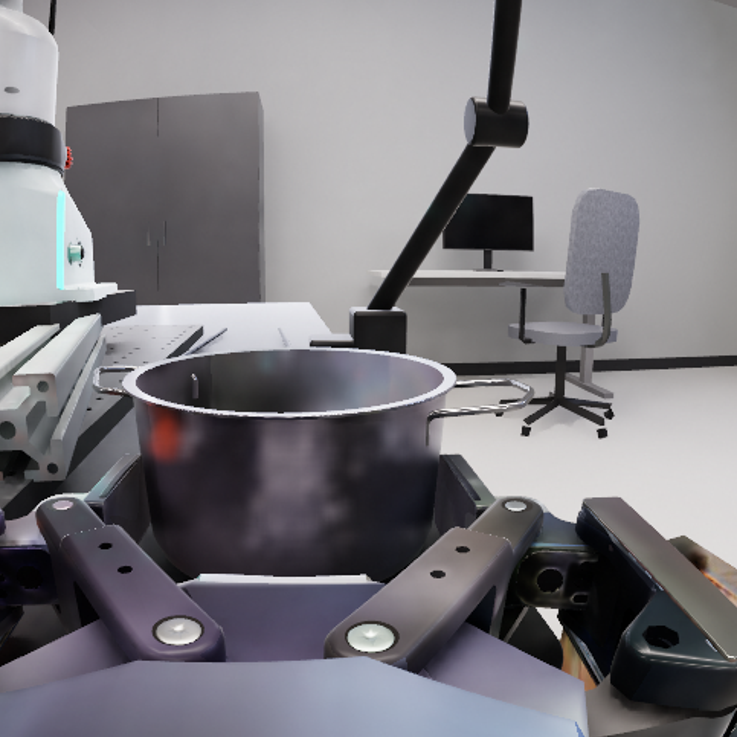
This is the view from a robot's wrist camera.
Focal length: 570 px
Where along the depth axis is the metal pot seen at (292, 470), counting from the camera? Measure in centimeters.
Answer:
Somewhere near 12.4 cm.
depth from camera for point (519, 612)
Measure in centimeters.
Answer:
It's roughly 11.3 cm from the lens.
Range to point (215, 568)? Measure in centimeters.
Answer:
That's 13.2 cm.
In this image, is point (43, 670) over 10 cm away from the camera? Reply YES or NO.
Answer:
NO
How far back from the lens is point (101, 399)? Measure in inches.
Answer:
Roughly 12.1 in.
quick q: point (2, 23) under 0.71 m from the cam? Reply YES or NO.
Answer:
YES
